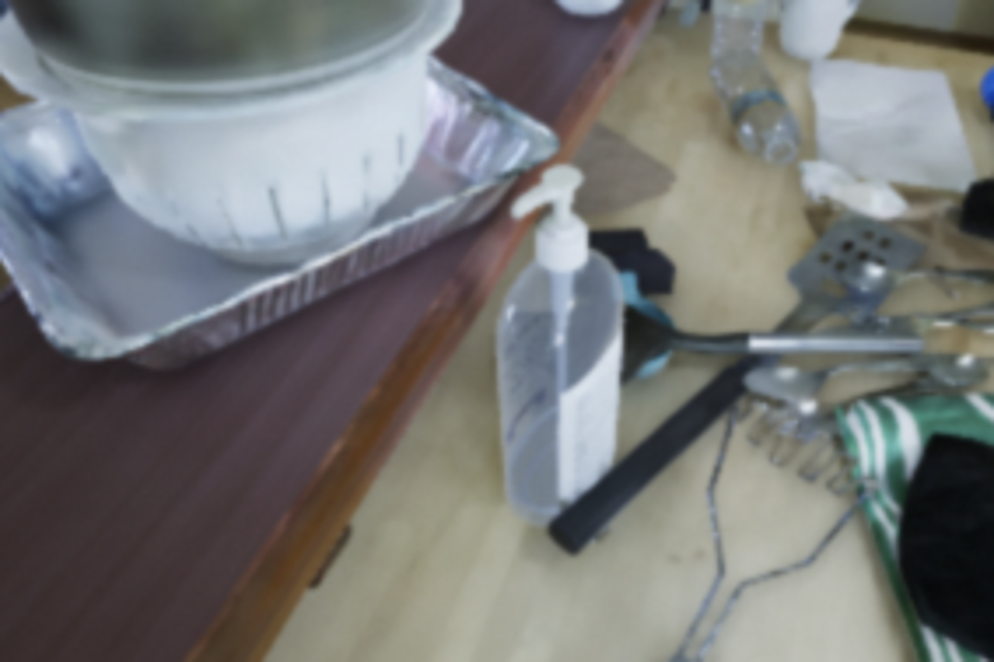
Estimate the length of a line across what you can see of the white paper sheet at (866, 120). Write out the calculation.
Real span ≈ 17.5 cm
Opposite edges: (815, 114), (961, 133)
Span in the image = √((961 − 815)² + (133 − 114)²) = 147 px
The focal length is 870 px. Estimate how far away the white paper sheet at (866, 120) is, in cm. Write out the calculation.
Distance from the camera = focal length × real span / span in the image = 870 × 17.5 / 147 = 103.6 cm
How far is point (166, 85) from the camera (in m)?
0.435
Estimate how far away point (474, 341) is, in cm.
74.6
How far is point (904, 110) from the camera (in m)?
1.072
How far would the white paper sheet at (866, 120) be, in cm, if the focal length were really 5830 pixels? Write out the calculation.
Distance from the camera = focal length × real span / span in the image = 5830 × 17.5 / 147 = 694.0 cm
